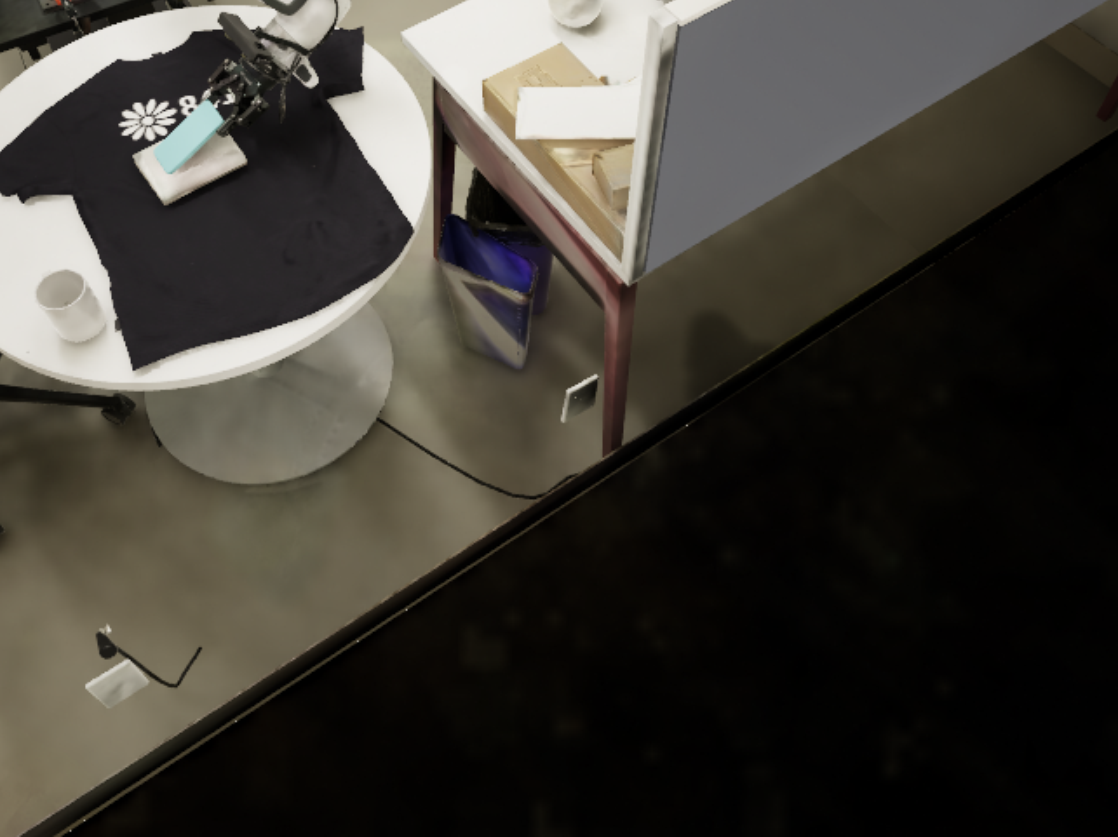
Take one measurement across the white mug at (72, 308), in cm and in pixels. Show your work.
True size ≈ 12.8 cm
Endpoints: (47, 270), (91, 337)
Size in pixels = √((91 − 47)² + (337 − 270)²) = 80 px
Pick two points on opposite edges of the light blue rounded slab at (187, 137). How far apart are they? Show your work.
True size ≈ 14.0 cm
Endpoints: (160, 164), (215, 111)
Size in pixels = √((215 − 160)² + (164 − 111)²) = 76 px
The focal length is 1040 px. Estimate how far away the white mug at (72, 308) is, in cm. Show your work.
Distance = focal length × true size ÷ size in pixels = 1040 × 12.8 ÷ 80 = 166.4 cm
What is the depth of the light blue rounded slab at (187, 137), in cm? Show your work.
Distance = focal length × true size ÷ size in pixels = 1040 × 14.0 ÷ 76 = 191.6 cm
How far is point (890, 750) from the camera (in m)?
2.062
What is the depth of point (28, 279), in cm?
180.7
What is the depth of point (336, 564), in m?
2.293
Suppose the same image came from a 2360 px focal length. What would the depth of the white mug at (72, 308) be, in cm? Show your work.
Distance = focal length × true size ÷ size in pixels = 2360 × 12.8 ÷ 80 = 377.6 cm
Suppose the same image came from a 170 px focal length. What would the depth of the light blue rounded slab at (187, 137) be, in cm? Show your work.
Distance = focal length × true size ÷ size in pixels = 170 × 14.0 ÷ 76 = 31.3 cm
